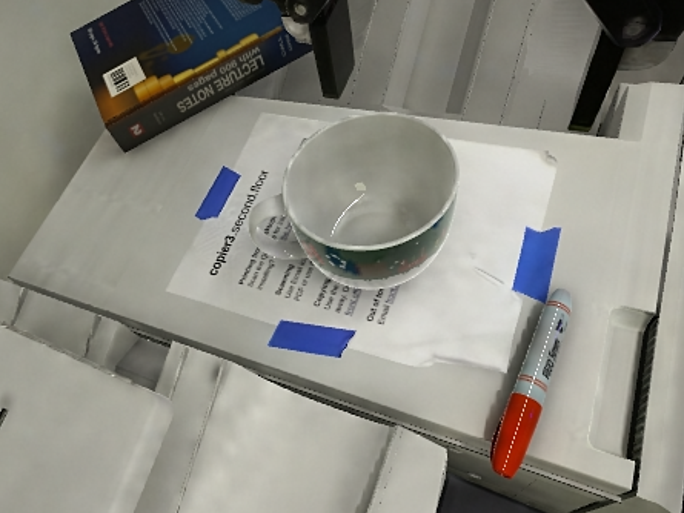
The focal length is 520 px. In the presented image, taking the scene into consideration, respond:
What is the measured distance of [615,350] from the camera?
0.398m

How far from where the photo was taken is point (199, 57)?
54.2 centimetres

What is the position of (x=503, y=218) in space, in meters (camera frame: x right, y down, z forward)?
(0.126, -0.029, 0.444)

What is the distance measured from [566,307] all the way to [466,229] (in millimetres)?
98

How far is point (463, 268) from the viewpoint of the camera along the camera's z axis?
42.5 centimetres

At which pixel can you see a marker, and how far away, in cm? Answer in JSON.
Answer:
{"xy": [538, 373], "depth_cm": 35.7}

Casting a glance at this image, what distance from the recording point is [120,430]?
0.243 metres

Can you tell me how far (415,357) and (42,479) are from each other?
257 mm

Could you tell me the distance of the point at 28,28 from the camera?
0.646 m

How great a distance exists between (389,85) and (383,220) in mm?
243

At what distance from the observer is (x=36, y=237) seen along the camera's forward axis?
0.500m

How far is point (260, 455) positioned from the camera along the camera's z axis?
1.072 feet

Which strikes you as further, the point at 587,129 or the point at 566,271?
the point at 566,271

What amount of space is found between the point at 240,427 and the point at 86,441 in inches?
4.24

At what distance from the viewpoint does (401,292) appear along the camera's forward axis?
0.420m

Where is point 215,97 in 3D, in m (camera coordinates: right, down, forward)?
(-0.138, -0.171, 0.555)

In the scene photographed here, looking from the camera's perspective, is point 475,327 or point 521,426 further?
point 475,327

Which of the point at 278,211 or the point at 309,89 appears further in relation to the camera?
the point at 309,89
